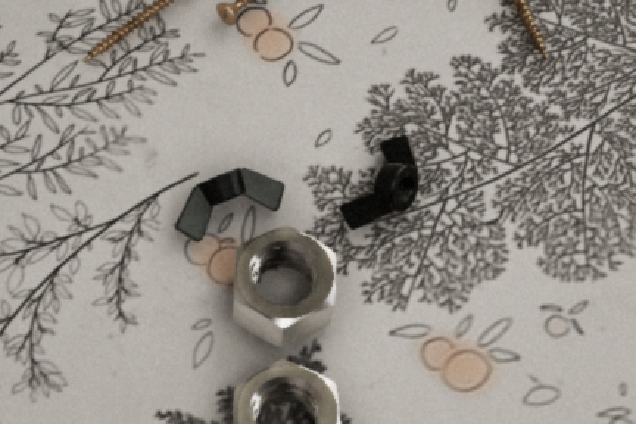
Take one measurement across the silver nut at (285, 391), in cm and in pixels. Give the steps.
Physical size ≈ 2.3 cm
Edge pixels: (234, 391), (337, 391)
Size in pixels = 337 − 234 = 103 px
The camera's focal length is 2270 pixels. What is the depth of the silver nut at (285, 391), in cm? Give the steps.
Distance = focal length × physical size / size in pixels = 2270 × 2.3 / 103 = 50.7 cm
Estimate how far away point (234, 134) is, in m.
0.54
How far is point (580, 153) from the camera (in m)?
0.55
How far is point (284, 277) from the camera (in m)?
0.53
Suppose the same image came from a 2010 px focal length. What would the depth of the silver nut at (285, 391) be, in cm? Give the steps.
Distance = focal length × physical size / size in pixels = 2010 × 2.3 / 103 = 44.9 cm
